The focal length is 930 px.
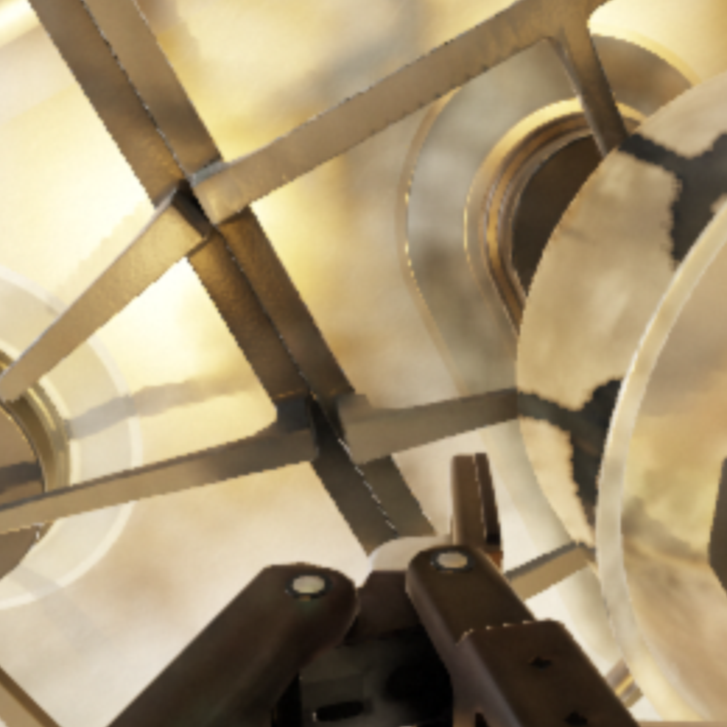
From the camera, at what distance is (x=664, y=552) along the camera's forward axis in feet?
0.945

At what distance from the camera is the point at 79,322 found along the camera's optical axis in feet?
0.854

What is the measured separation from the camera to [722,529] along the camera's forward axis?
0.157 meters

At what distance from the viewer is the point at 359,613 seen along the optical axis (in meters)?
0.116

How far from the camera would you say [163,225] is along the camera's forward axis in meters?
0.256

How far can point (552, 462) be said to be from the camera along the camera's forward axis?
227mm

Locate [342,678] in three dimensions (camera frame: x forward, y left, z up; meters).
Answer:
(0.111, 0.003, -0.040)

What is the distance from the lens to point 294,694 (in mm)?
112

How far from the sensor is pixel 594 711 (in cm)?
8.2

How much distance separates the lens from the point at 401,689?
4.51 inches
